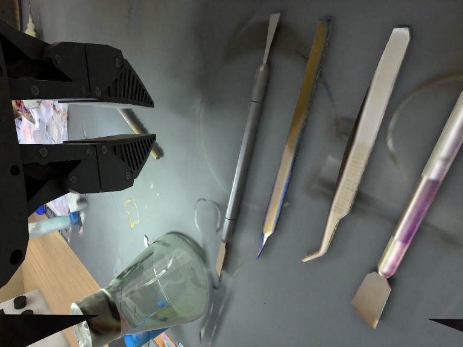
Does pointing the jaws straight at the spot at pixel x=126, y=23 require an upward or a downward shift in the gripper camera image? up
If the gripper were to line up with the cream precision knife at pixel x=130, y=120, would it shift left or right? left
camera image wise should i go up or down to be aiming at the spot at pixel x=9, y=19 up
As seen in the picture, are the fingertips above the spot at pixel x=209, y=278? yes
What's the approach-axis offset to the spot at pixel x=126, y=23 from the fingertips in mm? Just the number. 68
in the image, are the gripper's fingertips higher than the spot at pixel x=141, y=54 no
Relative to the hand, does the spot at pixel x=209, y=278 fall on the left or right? right
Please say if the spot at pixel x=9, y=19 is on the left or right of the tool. left
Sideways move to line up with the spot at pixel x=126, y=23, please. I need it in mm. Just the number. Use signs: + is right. -34
